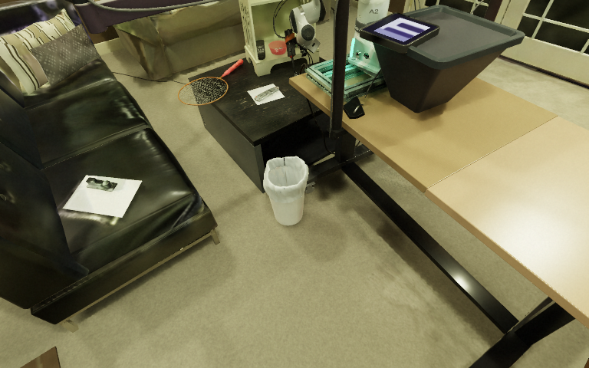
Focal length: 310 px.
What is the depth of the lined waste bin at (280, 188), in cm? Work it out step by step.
Physical size ≈ 19.3 cm
Edge pixels: (263, 186), (304, 192)
Size in pixels = √((304 − 263)² + (192 − 186)²) = 41 px
Depth = focal length × physical size ÷ size in pixels = 310 × 19.3 ÷ 41 = 145.9 cm
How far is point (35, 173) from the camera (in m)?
1.324
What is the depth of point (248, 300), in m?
1.384
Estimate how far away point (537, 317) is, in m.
1.011
